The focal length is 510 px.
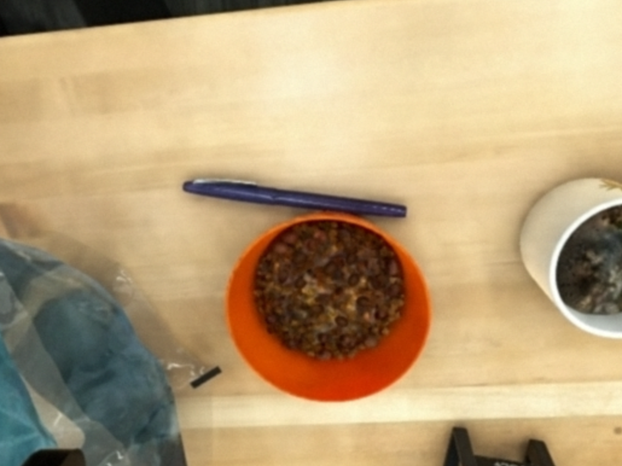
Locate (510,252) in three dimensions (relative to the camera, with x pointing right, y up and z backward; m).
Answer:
(0.129, -0.012, -0.331)

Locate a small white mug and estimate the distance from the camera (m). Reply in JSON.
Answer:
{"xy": [579, 198], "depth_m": 0.282}

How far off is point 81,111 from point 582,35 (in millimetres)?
310

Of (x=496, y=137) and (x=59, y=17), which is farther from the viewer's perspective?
(x=59, y=17)

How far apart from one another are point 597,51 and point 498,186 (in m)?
0.095

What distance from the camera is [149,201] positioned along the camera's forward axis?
1.112 feet

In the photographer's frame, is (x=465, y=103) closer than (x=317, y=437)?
Yes

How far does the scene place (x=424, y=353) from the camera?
358 millimetres

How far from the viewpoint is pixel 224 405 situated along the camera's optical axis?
0.385 m

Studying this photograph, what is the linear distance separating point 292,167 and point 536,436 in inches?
10.18

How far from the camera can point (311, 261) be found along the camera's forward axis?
0.328 meters

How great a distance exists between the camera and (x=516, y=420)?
0.370 meters

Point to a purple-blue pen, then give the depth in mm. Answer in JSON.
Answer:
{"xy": [320, 203], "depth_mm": 317}

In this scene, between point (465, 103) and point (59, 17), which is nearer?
point (465, 103)

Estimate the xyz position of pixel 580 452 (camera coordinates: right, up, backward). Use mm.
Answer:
(192, -155, -373)

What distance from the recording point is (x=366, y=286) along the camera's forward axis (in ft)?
1.080

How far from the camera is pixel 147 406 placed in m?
0.363

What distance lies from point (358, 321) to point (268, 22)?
198 millimetres

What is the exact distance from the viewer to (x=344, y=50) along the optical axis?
299 mm
